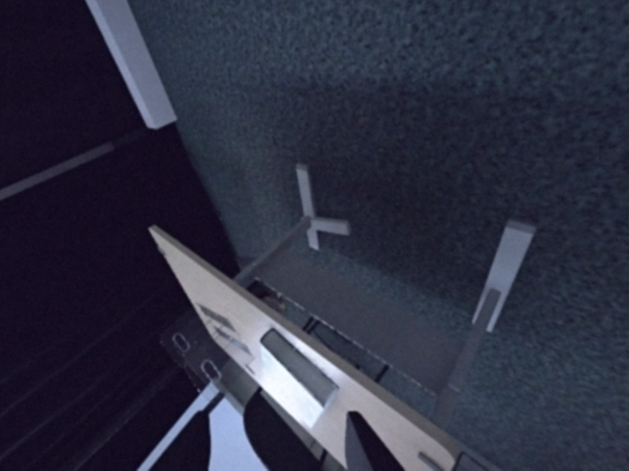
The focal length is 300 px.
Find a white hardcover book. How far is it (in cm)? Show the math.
Location: (283, 355)
Edge pixels: (260, 348), (326, 408)
Span in the image = √((326 - 260)² + (408 - 348)²) = 89 px
Physical span ≈ 15.0 cm
Depth = focal length · physical span / span in the image = 300 · 15.0 / 89 = 50.6 cm
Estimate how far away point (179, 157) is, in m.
1.894
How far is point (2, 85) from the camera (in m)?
1.318
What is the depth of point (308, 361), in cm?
50.7
